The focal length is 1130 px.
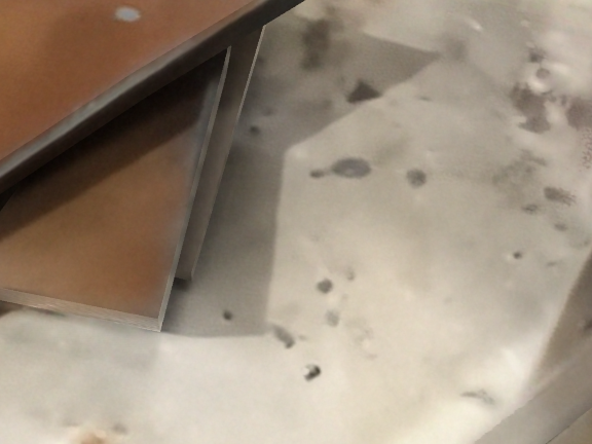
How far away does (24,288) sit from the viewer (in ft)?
1.376

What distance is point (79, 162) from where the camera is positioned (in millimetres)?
440

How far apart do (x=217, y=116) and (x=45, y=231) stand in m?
0.089

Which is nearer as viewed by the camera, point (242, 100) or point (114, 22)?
point (114, 22)

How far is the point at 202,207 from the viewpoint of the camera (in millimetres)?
456

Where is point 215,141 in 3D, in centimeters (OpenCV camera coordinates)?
(-3.3, -3.3, 46.7)

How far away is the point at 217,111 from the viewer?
47.2 cm

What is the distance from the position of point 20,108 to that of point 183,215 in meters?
0.074

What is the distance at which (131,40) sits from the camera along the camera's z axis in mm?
434

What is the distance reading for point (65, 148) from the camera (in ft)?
1.415

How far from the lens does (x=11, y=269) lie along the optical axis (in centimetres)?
42.2

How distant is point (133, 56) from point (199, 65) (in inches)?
1.53

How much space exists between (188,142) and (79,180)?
0.148 ft

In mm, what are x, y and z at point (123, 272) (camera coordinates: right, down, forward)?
(-65, 19, 423)

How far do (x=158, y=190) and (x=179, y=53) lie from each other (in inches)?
2.09

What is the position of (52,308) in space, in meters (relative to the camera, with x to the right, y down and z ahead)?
(-0.093, 0.033, 0.432)

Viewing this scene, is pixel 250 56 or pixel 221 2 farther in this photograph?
pixel 250 56

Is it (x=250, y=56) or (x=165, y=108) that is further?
(x=250, y=56)

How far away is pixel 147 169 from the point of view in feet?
1.444

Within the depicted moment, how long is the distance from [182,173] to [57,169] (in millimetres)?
49

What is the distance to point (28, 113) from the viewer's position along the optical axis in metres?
0.423
